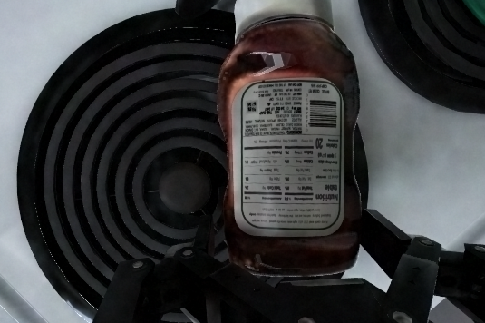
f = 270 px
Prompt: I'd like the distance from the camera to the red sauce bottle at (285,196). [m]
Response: 0.133 metres.

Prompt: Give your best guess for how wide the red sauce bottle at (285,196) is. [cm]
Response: 6.4 centimetres.

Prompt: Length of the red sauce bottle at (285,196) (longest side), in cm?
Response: 12.1 centimetres.

